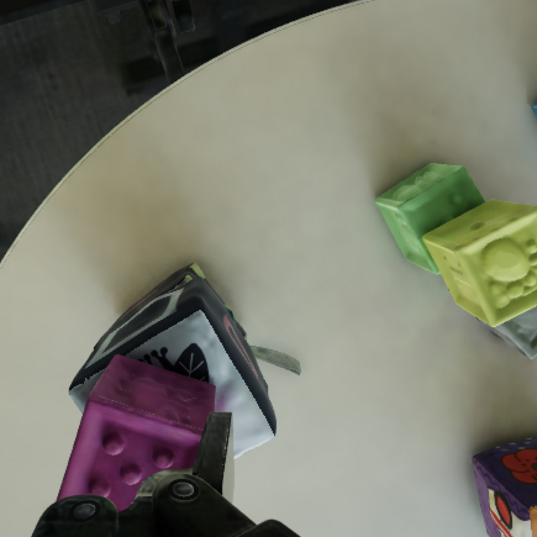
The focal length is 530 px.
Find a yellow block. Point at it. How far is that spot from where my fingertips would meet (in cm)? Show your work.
Where the fingertips would meet: pixel (373, 423), depth ≈ 16.3 cm
Yellow block: pixel (475, 259), depth ≈ 31.3 cm
Ahead = object depth - fingertip depth = 31.3 - 16.3 = 15.0 cm
Right of the fingertips ≈ 9.9 cm
Down from the fingertips ≈ -4.5 cm
Straight-line distance = √(ahead² + right² + down²) = √(15.0² + 9.9² + (-4.5)²) = 18.5 cm
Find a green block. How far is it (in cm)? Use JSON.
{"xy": [417, 211], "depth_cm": 36.2}
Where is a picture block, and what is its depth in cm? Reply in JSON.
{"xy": [167, 340], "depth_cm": 26.4}
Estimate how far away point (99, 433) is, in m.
0.217
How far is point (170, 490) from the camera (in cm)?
10.7
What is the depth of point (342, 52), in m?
0.396
